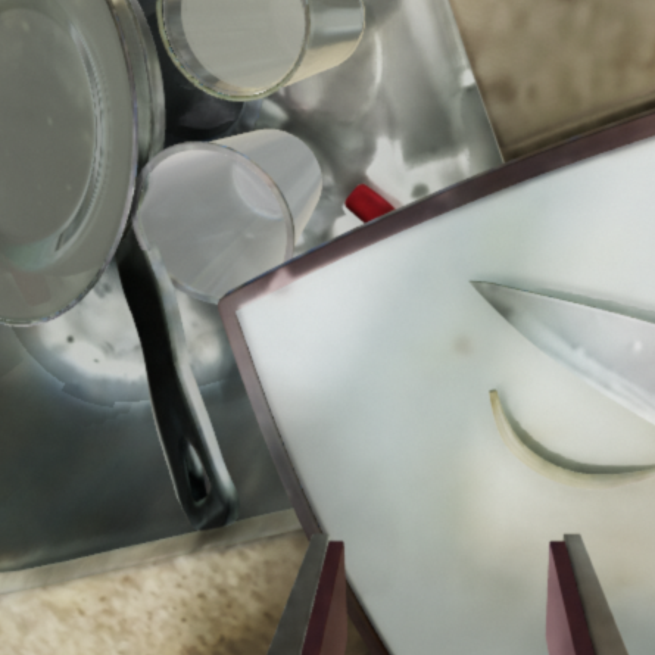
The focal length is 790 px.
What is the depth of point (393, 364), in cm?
30.1
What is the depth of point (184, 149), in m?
0.38
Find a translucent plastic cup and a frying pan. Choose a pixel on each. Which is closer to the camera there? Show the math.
Translucent plastic cup: at (228, 230), depth ≈ 46.4 cm
Frying pan: at (159, 343), depth ≈ 39.5 cm
Depths: 39.5 < 46.4
Closer: frying pan
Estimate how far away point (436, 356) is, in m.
0.30
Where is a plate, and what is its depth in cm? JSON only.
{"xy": [28, 47], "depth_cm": 42.2}
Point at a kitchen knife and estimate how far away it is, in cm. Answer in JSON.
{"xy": [601, 346], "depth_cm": 28.3}
